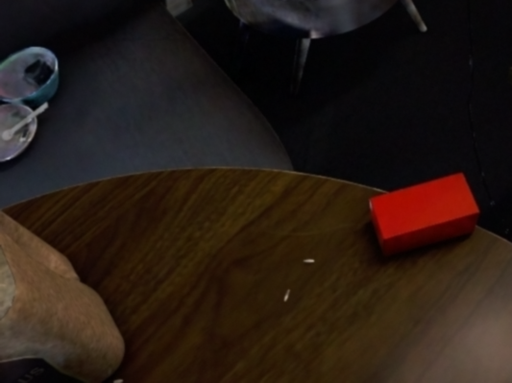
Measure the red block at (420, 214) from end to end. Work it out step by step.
Physical size ≈ 6.1 cm
Edge pixels: (374, 228), (474, 200)
Size in the image = √((474 − 374)² + (228 − 200)²) = 104 px
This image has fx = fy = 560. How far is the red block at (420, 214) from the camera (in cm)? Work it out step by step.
Distance from the camera = focal length × physical size / size in the image = 560 × 6.1 / 104 = 32.8 cm
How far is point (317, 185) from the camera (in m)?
0.39
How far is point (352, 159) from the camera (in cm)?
159.9
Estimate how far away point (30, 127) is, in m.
1.29
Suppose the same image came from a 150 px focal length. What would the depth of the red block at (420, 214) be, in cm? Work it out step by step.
Distance from the camera = focal length × physical size / size in the image = 150 × 6.1 / 104 = 8.8 cm
